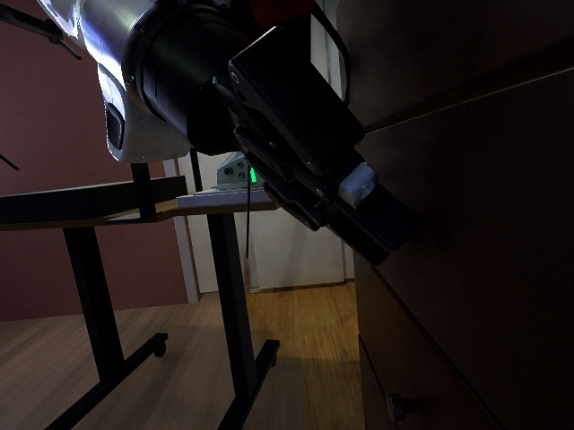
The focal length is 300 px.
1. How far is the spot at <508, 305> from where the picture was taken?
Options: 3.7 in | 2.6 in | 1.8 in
3.7 in
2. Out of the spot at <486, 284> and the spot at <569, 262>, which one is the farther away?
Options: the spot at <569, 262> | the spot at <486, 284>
the spot at <486, 284>
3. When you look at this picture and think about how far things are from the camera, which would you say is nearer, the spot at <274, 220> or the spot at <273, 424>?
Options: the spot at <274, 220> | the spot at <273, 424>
the spot at <273, 424>
